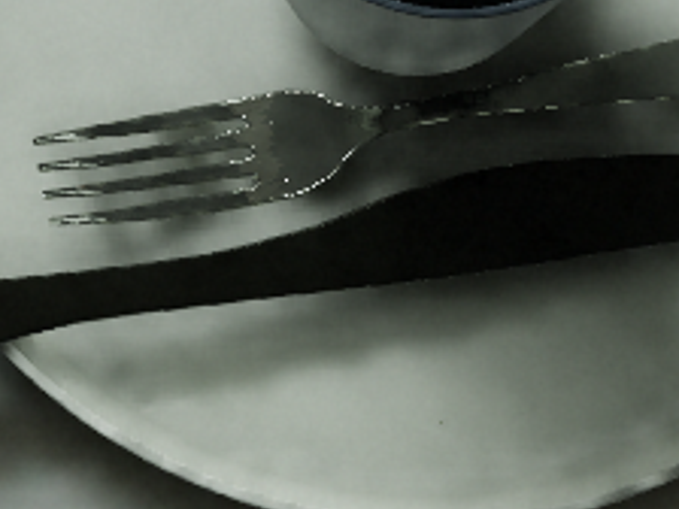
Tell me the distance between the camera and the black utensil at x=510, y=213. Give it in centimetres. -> 133 cm
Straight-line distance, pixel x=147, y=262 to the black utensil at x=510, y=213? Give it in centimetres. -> 8 cm
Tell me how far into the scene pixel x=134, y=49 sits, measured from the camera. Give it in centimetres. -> 134 cm
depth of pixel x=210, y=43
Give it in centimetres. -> 134 cm
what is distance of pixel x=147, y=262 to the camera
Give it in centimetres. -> 133 cm
